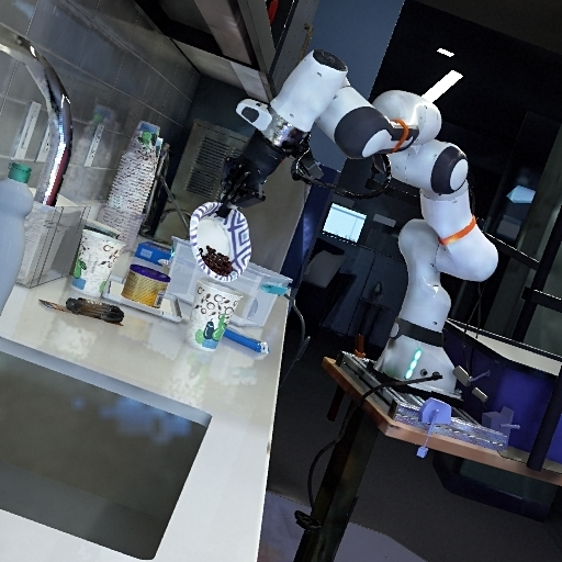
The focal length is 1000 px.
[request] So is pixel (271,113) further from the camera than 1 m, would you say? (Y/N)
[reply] Y.
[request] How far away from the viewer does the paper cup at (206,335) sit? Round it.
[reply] The camera is 1.8 m from the paper cup at (206,335).
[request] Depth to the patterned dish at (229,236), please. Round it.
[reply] That's 1.9 m.
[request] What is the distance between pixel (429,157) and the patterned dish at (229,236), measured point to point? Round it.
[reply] ~0.5 m
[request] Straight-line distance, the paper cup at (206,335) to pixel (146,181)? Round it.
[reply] Straight line: 1.2 m.
